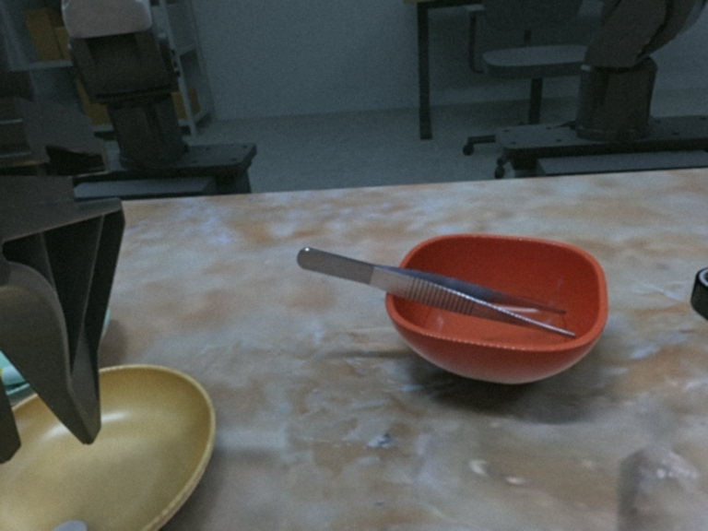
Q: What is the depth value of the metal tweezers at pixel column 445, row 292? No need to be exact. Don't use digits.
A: twenty-three centimetres
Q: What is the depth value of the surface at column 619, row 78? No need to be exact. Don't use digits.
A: forty-four centimetres
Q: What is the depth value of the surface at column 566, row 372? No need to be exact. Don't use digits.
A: twenty-four centimetres
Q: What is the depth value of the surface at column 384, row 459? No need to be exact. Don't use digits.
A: twenty-one centimetres
